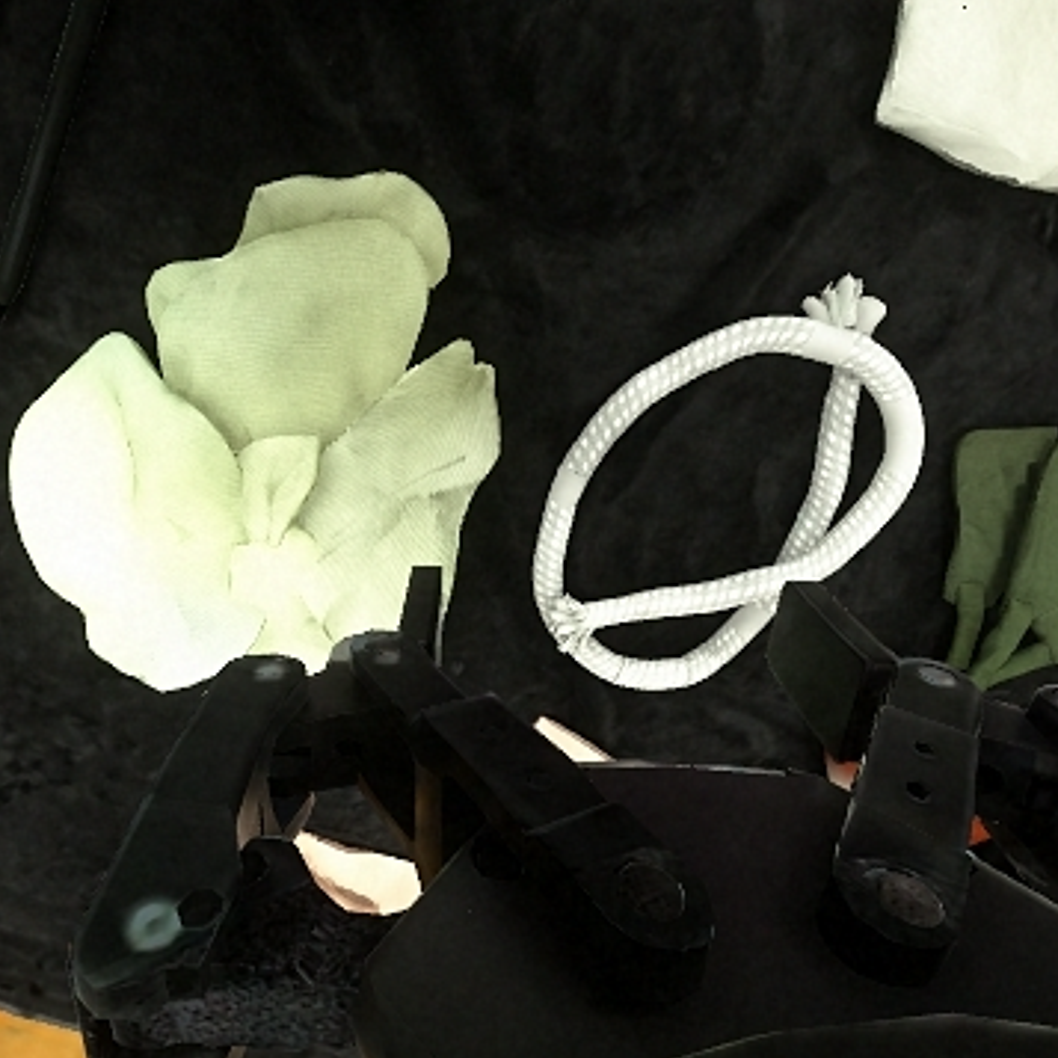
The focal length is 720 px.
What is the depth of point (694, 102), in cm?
27.8
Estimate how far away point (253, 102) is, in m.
0.274
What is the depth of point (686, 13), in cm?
26.9
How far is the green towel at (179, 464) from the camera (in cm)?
29.0
